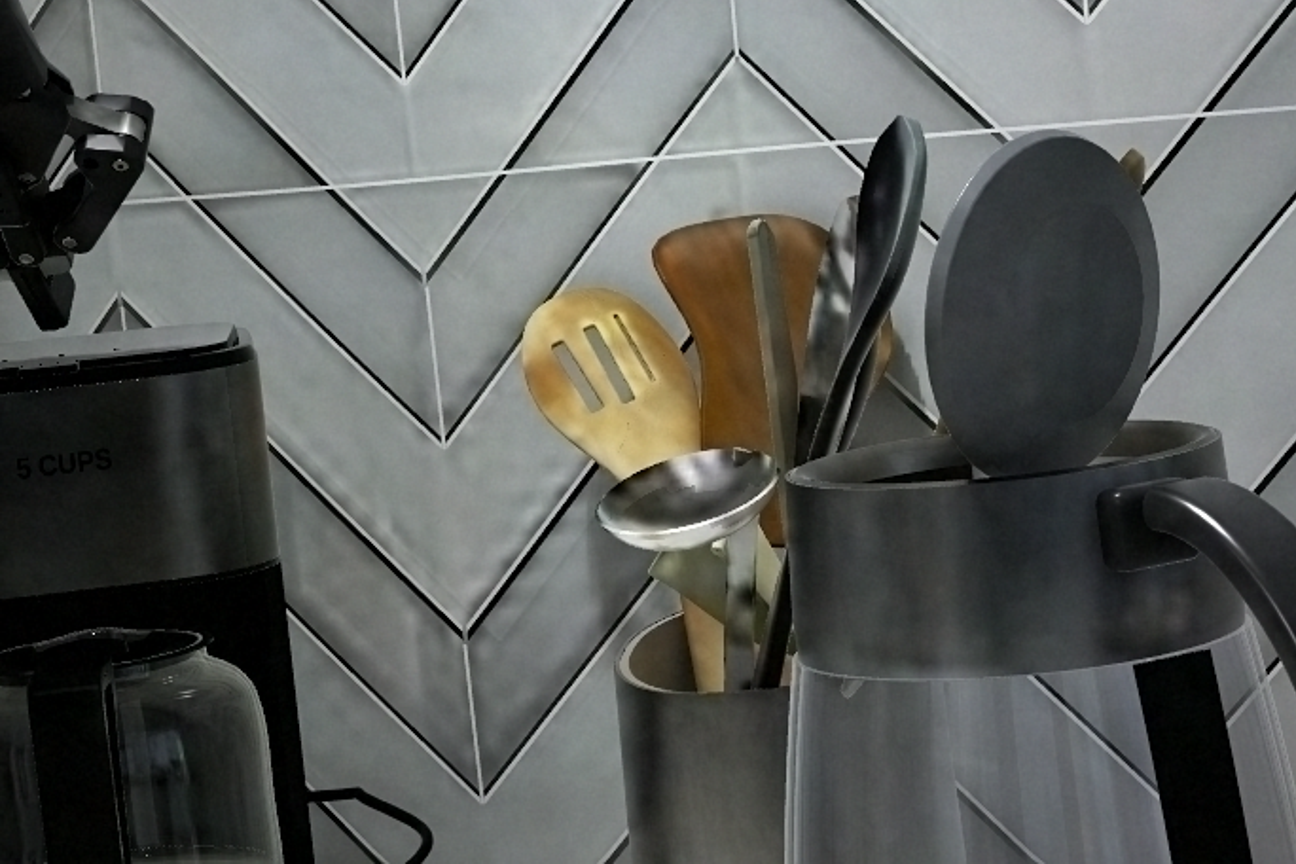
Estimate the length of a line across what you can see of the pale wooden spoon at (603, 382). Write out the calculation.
Physical size ≈ 5.9 cm
Edge pixels: (538, 407), (681, 353)
Apparent size = √((681 − 538)² + (407 − 353)²) = 153 px
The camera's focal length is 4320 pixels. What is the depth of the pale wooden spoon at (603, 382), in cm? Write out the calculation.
Depth = focal length × physical size / apparent size = 4320 × 5.9 / 153 = 166.6 cm
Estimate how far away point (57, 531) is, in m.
1.52
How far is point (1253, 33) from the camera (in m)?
1.59
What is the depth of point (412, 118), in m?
1.75
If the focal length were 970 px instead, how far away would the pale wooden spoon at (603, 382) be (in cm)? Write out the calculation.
Depth = focal length × physical size / apparent size = 970 × 5.9 / 153 = 37.4 cm
